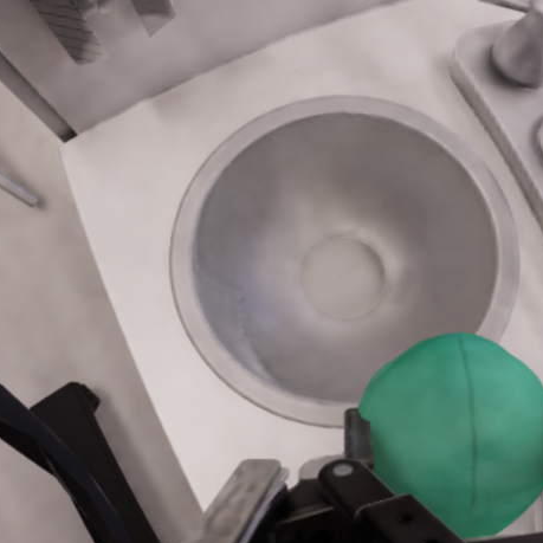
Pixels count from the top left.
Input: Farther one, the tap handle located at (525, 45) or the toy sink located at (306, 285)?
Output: The toy sink.
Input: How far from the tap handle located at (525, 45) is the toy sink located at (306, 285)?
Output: 17.5 centimeters.
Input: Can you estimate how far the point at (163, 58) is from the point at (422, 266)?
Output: 17.8 centimeters.
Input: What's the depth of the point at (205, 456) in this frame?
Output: 23.4 centimeters.
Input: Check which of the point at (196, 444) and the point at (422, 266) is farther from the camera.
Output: The point at (422, 266).
